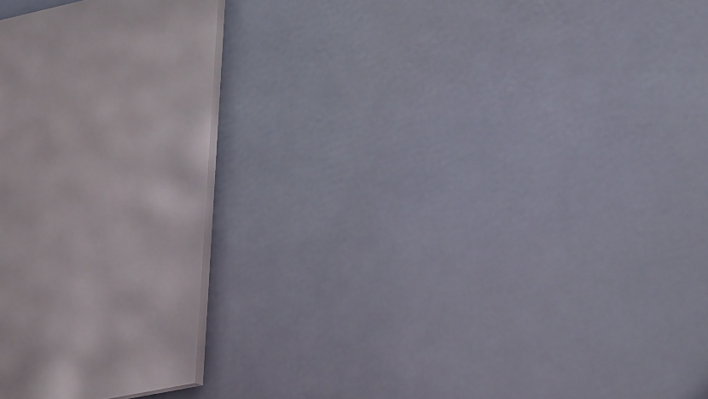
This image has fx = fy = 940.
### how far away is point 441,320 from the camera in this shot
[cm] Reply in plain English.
Point 441,320 sits 21.0 cm from the camera.

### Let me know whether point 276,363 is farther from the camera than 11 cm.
yes

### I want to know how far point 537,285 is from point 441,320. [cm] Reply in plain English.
In the real scene, point 537,285 and point 441,320 are separated by 2.2 cm, point to point.

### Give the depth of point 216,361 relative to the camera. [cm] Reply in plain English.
In this image, the depth of point 216,361 is roughly 22.3 cm.

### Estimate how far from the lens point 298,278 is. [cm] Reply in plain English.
Measured from the camera, point 298,278 is 22.3 cm away.

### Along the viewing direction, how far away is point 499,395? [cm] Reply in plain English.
In this image, the depth of point 499,395 is roughly 20.0 cm.

